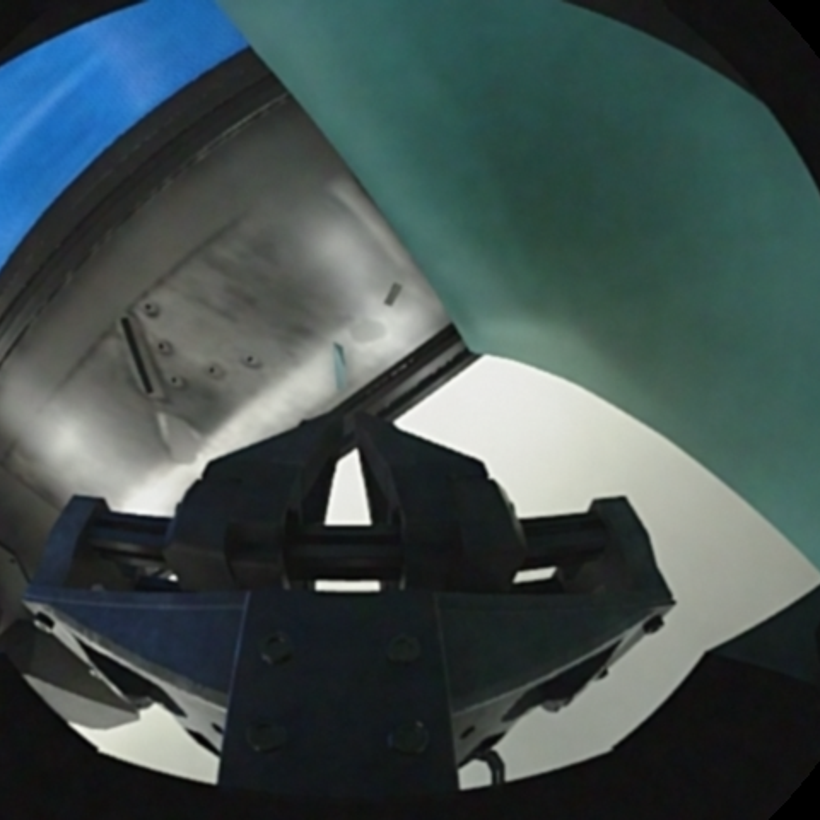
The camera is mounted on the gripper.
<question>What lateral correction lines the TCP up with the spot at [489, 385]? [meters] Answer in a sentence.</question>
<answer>The arm's lateral step to align the jaws with the spot at [489, 385] is 0.183 meters right.</answer>
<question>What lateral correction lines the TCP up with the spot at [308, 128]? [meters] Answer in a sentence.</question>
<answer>The arm's lateral step to align the jaws with the spot at [308, 128] is 0.019 meters left.</answer>
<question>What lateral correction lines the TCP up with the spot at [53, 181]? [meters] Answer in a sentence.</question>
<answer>The arm's lateral step to align the jaws with the spot at [53, 181] is 0.130 meters left.</answer>
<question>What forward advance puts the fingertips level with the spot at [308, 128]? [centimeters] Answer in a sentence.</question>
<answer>The forward offset of the spot at [308, 128] from the gripper's fingertips along the gripper's pointing direction is 6.2 centimeters.</answer>
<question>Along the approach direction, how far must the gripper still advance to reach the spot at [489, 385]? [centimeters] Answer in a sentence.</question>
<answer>For the fingertips to be even with the spot at [489, 385], the arm must advance 31.7 centimeters.</answer>
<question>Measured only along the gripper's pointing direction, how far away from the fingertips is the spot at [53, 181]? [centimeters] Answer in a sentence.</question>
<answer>Along where the gripper points, the separation between its tips and the spot at [53, 181] is 2.0 centimeters.</answer>
